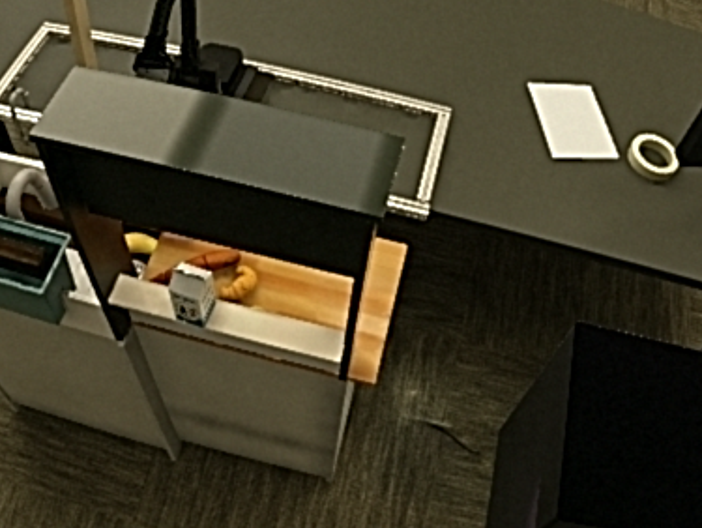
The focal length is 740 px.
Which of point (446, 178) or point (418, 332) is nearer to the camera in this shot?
point (446, 178)

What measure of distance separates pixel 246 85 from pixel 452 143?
15.53 inches

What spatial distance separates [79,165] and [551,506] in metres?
0.80

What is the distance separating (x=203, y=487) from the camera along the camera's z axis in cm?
148.1

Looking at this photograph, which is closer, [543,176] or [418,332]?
[543,176]

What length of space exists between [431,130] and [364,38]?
0.914 feet

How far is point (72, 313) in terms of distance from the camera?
100.2 cm

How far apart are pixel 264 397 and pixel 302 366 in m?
0.17

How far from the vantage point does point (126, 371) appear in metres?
1.16

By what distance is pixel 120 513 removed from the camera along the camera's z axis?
1435mm

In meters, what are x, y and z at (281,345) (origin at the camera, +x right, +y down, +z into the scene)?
(-0.089, 0.102, 0.933)

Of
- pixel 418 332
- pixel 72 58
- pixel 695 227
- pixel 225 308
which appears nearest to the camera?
pixel 225 308

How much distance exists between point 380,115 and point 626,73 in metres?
0.58

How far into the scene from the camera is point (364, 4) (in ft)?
5.04

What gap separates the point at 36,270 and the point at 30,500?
751 millimetres

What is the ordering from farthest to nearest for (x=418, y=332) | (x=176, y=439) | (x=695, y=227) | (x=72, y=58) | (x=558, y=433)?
(x=418, y=332) > (x=176, y=439) > (x=72, y=58) > (x=695, y=227) > (x=558, y=433)

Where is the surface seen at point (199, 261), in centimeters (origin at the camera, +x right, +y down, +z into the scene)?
(-22.5, -0.5, 108.2)

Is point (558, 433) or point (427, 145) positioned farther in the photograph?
point (427, 145)

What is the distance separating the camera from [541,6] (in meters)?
1.60

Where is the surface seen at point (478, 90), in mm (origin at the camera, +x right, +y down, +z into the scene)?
(246, -344, 1421)

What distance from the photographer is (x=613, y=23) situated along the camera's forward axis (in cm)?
160.3

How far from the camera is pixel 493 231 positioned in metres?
1.25

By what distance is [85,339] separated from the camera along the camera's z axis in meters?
1.09
